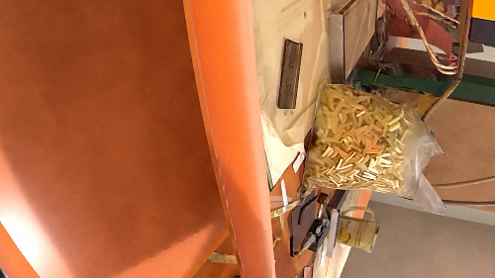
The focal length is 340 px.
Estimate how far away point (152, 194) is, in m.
0.207
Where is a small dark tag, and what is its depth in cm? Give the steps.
Pixel: (290, 57)
Edges: (286, 108), (294, 40)
Size in the image = √((294 − 286)² + (108 − 40)²) = 68 px
Real size ≈ 7.8 cm
Distance from the camera = focal length × real size ÷ size in the image = 340 × 7.8 ÷ 68 = 39.0 cm
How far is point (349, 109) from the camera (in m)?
0.454
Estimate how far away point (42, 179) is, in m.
0.131
